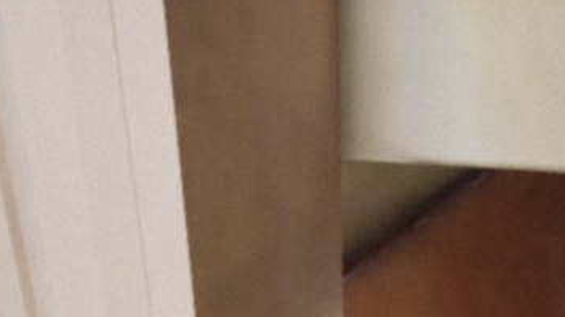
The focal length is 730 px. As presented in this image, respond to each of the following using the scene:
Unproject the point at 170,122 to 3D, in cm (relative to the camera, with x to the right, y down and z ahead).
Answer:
(-1.8, -0.6, 12.3)

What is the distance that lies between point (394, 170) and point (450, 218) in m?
0.090

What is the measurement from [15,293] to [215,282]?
0.057 m

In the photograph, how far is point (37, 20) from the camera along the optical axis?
13.4 cm

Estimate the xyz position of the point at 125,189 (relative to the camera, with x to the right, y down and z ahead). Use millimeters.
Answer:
(-28, 6, 135)

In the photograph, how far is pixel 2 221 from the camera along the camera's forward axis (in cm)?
16.3

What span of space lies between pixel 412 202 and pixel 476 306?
7.7cm

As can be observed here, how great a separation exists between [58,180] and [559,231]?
1.505 feet

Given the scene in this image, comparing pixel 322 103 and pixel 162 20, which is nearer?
pixel 162 20

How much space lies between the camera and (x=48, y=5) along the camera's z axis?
0.131 metres

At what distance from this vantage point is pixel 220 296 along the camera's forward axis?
0.459 feet

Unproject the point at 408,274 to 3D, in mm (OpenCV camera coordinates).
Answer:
(63, 58, 359)

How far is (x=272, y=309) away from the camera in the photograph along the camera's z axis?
6.10 inches

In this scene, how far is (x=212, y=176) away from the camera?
0.132m

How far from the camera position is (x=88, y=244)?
0.147 metres

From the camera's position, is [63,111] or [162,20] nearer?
[162,20]

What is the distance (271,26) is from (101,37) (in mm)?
30

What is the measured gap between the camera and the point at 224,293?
5.54 inches

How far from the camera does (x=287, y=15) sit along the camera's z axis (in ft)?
0.462

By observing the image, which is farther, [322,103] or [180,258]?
[322,103]

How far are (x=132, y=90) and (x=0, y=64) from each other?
1.52 inches
